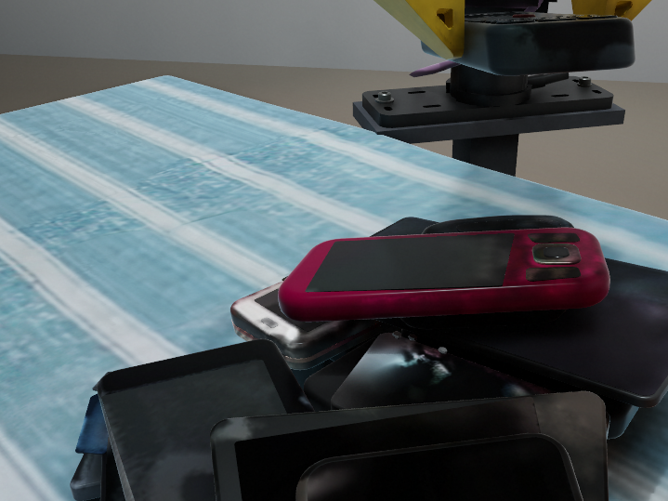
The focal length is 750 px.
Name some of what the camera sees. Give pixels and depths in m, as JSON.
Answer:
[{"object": "black keypad phone", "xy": [531, 49], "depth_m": 0.206}, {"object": "pink phone", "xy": [437, 259], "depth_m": 0.269}]

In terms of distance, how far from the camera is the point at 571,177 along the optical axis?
1.647 metres

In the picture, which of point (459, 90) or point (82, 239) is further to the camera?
point (459, 90)

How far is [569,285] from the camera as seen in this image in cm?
24.3

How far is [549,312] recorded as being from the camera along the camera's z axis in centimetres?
25.9

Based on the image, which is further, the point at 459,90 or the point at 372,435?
the point at 459,90

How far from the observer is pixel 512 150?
2.026ft

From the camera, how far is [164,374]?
0.264 meters

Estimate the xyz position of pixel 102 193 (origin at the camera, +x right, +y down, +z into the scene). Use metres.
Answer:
(-0.147, -0.036, 0.492)

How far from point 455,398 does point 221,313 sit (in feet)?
0.496

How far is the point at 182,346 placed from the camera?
337 millimetres

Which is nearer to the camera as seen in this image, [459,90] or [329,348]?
[329,348]

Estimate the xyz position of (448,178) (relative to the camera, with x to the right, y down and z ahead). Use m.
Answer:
(0.074, -0.046, 0.486)

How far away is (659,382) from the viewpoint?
225 millimetres

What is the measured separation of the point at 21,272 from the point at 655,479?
1.046 ft

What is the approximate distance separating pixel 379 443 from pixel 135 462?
0.246 ft

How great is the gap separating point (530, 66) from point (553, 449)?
0.104m

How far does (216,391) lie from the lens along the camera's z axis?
0.254 meters
